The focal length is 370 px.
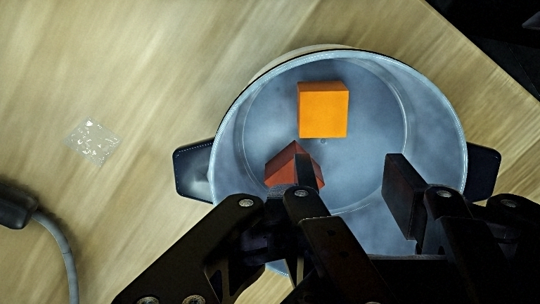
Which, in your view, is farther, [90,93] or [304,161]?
[90,93]

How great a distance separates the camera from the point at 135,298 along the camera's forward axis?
81 millimetres

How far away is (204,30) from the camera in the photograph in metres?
0.213

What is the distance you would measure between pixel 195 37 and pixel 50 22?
82mm

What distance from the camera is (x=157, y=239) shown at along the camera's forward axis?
268 millimetres

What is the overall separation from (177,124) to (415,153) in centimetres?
14.8

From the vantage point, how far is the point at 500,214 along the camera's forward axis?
0.115 meters

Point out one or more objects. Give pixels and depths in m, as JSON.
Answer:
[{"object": "lamp cord", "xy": [72, 280], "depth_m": 0.265}, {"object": "orange block", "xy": [330, 108], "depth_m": 0.199}]

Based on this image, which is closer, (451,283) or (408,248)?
(451,283)

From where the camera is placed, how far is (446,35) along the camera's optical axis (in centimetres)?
21.2

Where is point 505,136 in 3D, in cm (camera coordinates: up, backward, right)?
(0.9, -23.4, 14.7)

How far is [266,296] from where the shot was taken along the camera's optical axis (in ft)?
0.941

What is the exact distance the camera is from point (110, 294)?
0.289m

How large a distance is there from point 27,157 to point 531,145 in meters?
0.324

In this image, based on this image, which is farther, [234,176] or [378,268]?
[234,176]

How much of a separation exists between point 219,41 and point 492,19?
671 millimetres

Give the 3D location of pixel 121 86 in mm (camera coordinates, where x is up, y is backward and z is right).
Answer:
(40, -226, -89)

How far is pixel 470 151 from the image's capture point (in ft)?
0.592
